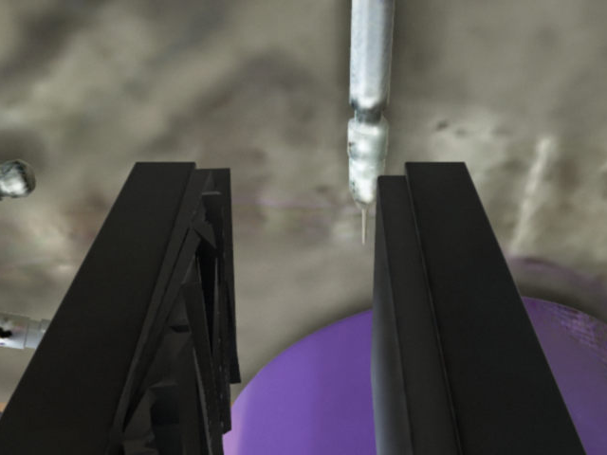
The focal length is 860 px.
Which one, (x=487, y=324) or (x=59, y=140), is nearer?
(x=487, y=324)

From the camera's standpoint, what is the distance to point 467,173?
89 millimetres

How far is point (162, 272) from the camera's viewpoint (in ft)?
0.234

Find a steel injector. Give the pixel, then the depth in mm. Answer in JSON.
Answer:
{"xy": [11, 175], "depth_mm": 165}

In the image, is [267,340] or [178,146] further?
[267,340]

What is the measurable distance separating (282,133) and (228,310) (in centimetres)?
8.6

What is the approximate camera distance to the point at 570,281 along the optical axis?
0.694 ft

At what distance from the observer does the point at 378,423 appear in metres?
0.088

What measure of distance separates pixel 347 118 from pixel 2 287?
3.60 inches

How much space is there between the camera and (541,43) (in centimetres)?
16.6

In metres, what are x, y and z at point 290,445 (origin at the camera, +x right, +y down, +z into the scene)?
(-0.003, 0.048, 0.189)

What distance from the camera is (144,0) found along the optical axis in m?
0.156

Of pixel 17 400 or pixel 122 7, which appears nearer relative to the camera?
pixel 17 400

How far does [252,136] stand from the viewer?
177 millimetres

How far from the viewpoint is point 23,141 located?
17.6 centimetres

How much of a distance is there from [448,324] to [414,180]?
0.025 meters

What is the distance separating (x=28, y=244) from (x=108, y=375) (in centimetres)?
14.2

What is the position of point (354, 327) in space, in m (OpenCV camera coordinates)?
(0.012, 0.024, 0.204)
